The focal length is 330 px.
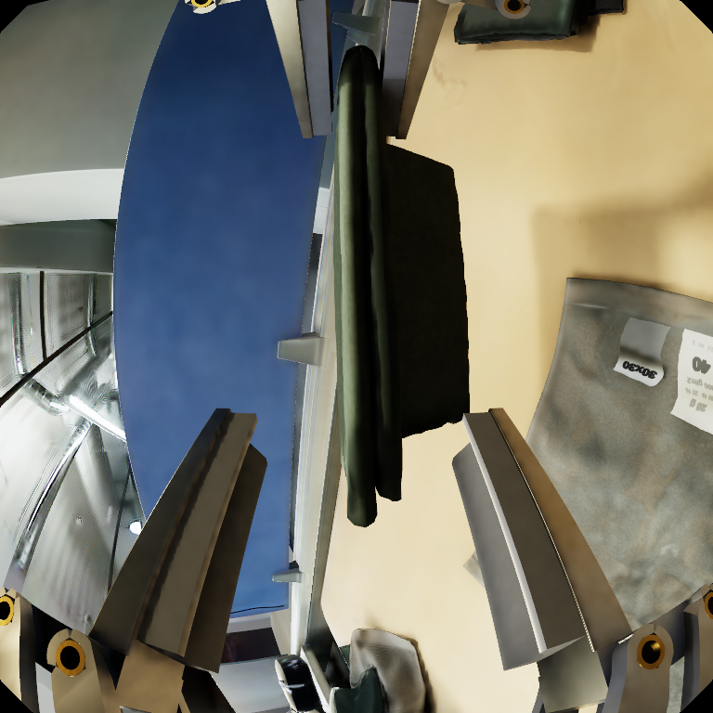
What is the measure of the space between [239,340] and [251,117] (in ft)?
1.124

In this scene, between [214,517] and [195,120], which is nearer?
[214,517]

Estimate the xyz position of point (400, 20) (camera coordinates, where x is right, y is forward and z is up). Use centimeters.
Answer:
(1.3, 6.0, 9.7)

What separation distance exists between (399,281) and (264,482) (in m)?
0.542

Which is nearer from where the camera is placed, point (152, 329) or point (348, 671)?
point (152, 329)

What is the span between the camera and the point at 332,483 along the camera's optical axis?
617 mm

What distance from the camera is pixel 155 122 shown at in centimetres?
32.8

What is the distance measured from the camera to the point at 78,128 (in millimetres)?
534

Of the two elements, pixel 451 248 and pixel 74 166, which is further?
pixel 74 166

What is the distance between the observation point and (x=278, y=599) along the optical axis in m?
0.717

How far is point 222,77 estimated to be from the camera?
1.116 ft

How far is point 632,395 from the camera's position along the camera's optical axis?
159mm

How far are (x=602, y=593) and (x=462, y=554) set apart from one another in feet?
1.077

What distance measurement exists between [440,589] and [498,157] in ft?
1.590

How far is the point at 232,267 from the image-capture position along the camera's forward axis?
0.447 metres

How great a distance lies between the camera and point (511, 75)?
224 millimetres

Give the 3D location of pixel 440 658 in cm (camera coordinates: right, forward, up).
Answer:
(11.3, 30.4, -40.5)
